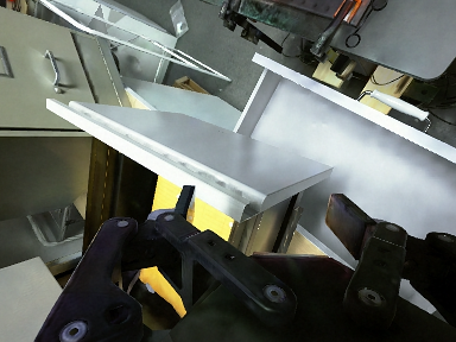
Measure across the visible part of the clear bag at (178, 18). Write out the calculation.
Physical size ≈ 23.4 cm
Edge pixels: (174, 4), (183, 34)
Size in the image = √((183 - 174)² + (34 - 4)²) = 31 px
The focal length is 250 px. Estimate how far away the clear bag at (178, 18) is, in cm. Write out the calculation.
Depth = focal length · physical size / size in the image = 250 · 23.4 / 31 = 188.7 cm
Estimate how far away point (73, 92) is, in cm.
66.7
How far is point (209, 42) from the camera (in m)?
1.664
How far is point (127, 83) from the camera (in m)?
0.964
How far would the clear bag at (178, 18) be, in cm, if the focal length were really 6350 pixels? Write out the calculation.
Depth = focal length · physical size / size in the image = 6350 · 23.4 / 31 = 4793.2 cm
